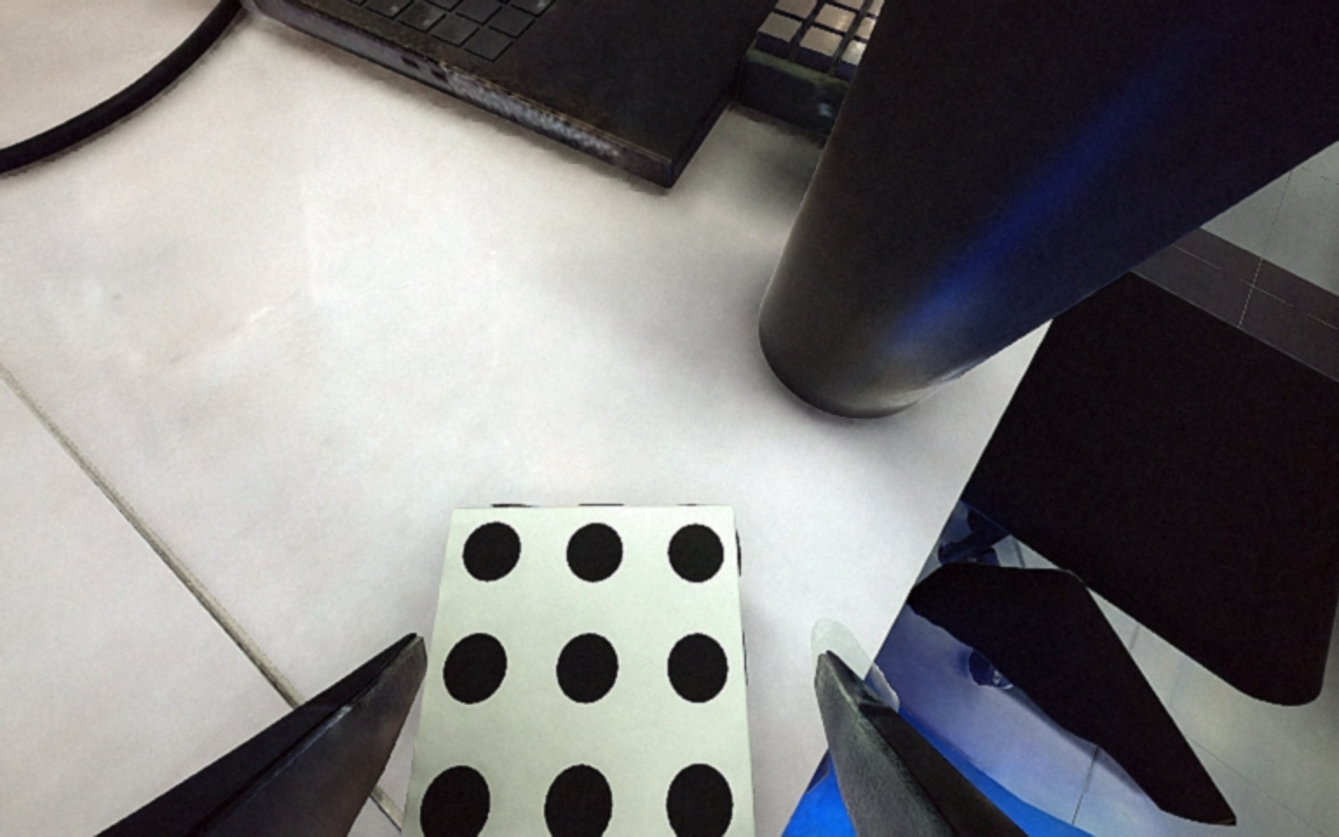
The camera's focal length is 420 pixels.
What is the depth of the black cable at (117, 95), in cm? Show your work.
True size ~ 12.2 cm
Edges: (4, 172), (235, 17)
Apparent size = sqrt((235 - 4)**2 + (172 - 17)**2) = 278 px
Distance = focal length * true size / apparent size = 420 * 12.2 / 278 = 18.4 cm
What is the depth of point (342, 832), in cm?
7.2
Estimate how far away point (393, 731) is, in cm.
8.2
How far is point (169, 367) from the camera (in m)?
0.15
